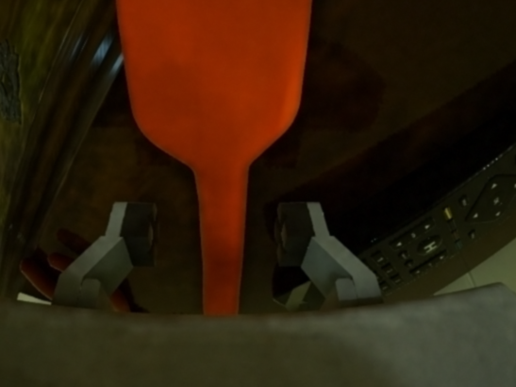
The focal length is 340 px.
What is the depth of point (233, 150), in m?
0.113
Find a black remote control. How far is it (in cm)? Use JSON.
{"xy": [426, 204], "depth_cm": 11.4}
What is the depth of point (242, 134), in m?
0.109
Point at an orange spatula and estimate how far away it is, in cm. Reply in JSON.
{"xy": [226, 75], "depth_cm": 9.5}
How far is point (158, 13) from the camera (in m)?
0.084
